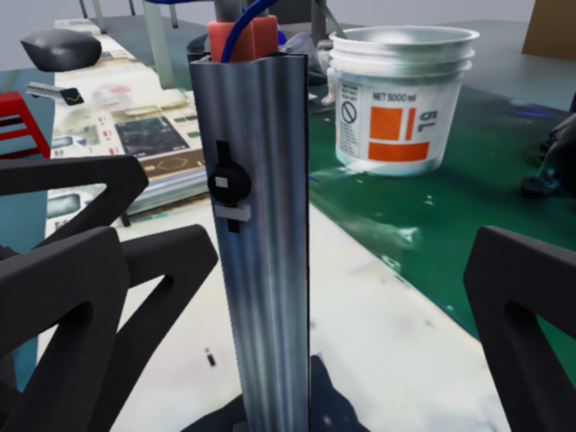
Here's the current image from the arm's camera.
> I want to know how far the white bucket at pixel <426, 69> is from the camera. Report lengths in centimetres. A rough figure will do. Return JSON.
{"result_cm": 51}
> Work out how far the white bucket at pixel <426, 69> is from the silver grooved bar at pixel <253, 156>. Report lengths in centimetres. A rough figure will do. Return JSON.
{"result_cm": 47}
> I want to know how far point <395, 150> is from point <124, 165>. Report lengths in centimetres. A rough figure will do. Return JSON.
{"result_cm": 49}
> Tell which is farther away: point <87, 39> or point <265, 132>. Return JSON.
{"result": "point <87, 39>"}
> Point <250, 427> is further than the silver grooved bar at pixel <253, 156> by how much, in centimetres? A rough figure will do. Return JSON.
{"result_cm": 9}
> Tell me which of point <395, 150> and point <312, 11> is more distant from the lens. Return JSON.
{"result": "point <312, 11>"}
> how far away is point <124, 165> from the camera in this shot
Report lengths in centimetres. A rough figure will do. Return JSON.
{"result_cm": 15}
